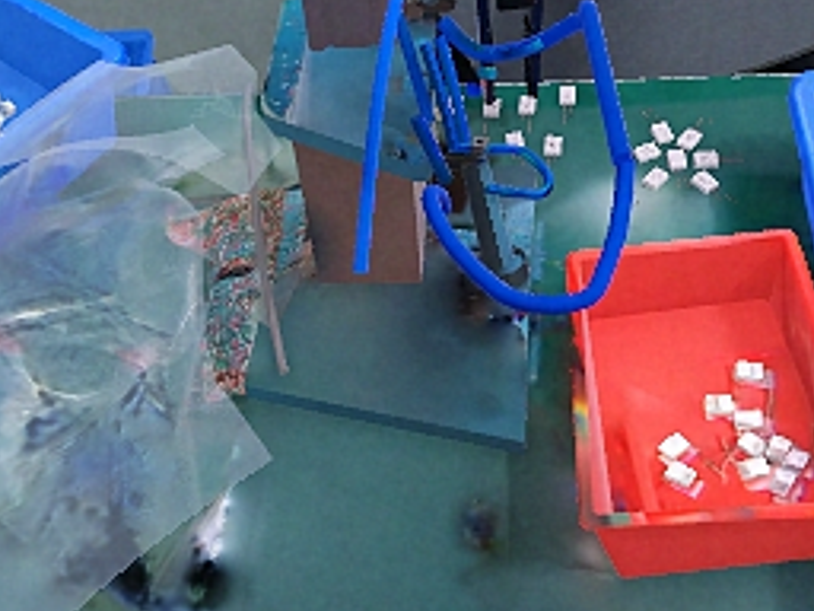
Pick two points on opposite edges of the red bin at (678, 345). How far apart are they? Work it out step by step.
Real size ~ 19.4 cm
Edge pixels: (698, 239), (733, 566)
Size in pixels = sqrt((733 - 698)**2 + (566 - 239)**2) = 329 px
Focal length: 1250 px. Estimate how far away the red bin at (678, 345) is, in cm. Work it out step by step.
Distance = focal length * real size / size in pixels = 1250 * 19.4 / 329 = 73.7 cm
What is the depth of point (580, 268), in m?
0.735
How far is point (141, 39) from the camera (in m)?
1.442
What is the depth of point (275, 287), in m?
0.811
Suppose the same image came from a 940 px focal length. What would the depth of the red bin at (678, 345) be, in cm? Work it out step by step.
Distance = focal length * real size / size in pixels = 940 * 19.4 / 329 = 55.4 cm
